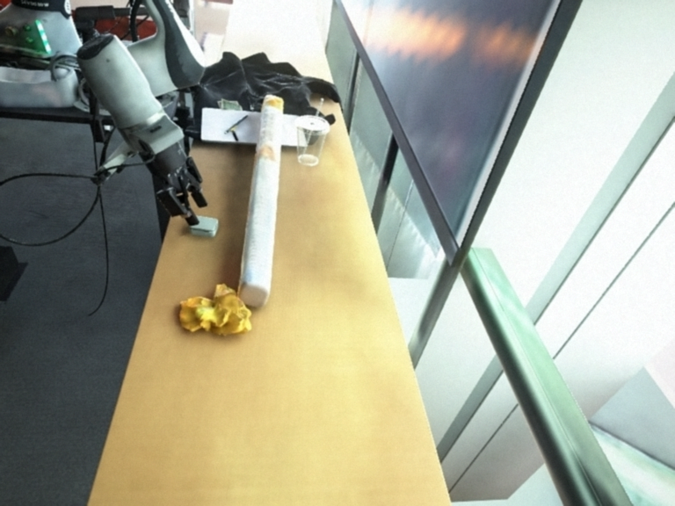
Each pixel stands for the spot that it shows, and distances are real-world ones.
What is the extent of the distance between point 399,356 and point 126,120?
62.3cm

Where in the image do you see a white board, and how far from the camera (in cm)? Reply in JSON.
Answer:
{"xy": [215, 126], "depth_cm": 125.5}

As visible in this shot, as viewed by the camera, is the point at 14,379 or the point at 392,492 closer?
the point at 392,492

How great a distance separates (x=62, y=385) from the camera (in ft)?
4.46

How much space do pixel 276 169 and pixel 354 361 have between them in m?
0.51

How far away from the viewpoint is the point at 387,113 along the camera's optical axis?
3.626 ft

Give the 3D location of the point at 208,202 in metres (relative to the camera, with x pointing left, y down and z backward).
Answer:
(0.301, -0.118, -1.022)

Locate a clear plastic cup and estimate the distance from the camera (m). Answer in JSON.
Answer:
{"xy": [311, 150], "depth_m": 1.183}

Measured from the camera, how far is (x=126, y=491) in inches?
21.43

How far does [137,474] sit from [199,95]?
1161 mm

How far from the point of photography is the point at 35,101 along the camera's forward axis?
1.03m

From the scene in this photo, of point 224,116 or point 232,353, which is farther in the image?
point 224,116

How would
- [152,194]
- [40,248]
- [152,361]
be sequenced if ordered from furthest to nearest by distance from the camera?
[152,194] → [40,248] → [152,361]

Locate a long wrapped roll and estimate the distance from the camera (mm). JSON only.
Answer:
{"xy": [270, 133], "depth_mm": 1148}

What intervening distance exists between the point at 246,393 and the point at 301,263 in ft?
1.04

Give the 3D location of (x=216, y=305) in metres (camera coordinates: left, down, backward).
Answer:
(0.206, 0.089, -0.747)

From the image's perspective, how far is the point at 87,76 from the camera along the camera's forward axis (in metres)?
0.71

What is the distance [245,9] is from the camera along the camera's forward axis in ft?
7.92

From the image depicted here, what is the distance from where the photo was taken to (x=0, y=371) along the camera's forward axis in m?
1.36

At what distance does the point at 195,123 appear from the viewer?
127.8cm
